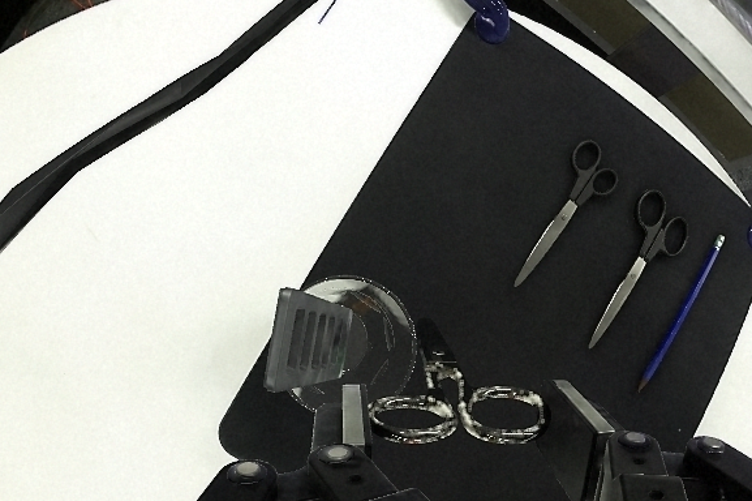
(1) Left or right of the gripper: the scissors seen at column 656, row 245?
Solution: right
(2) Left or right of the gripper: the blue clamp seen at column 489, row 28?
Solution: right
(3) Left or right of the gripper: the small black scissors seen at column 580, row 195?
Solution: right
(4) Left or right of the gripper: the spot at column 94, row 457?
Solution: left
